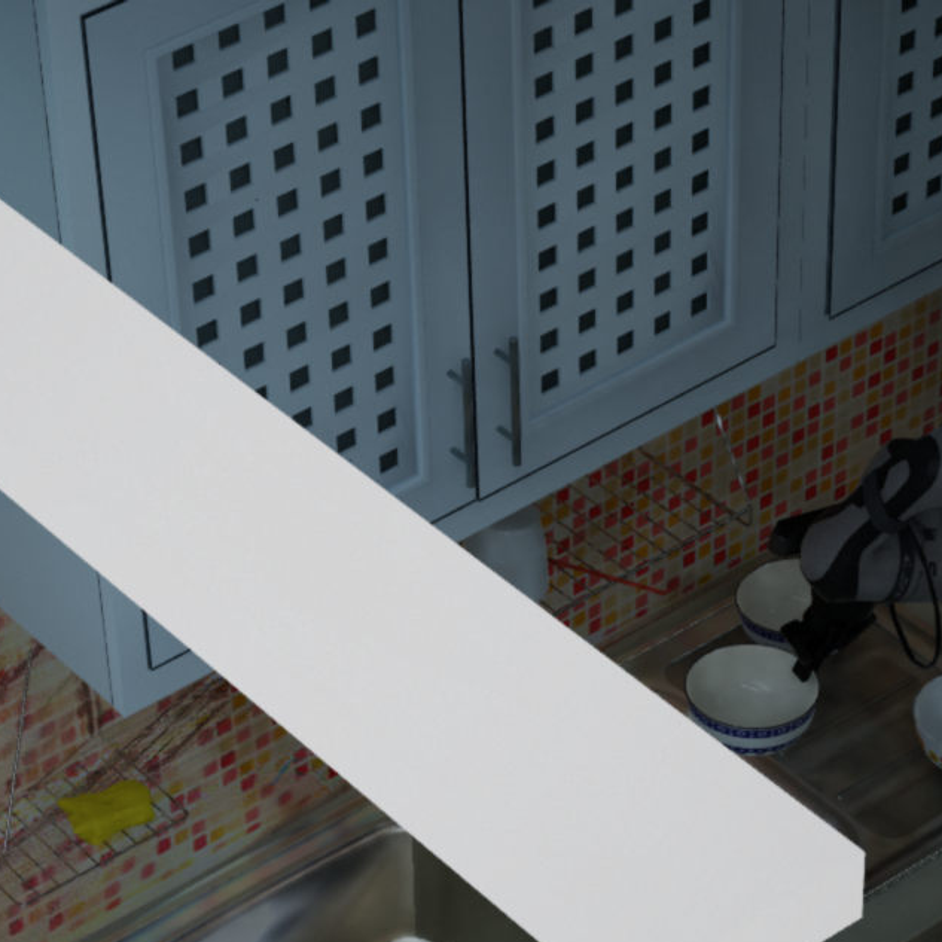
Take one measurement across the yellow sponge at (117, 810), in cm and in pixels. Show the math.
Real size ≈ 9.2 cm
Opposite edges: (71, 824), (153, 800)
Apparent size = sqrt((153 - 71)^2 + (824 - 800)^2) = 85 px
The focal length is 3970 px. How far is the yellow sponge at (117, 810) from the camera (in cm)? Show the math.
Depth = focal length * real size / apparent size = 3970 * 9.2 / 85 = 429.7 cm
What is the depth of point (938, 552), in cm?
426.9
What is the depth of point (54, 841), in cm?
437.7
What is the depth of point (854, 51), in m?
4.029
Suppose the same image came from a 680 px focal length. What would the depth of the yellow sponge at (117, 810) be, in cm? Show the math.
Depth = focal length * real size / apparent size = 680 * 9.2 / 85 = 73.6 cm
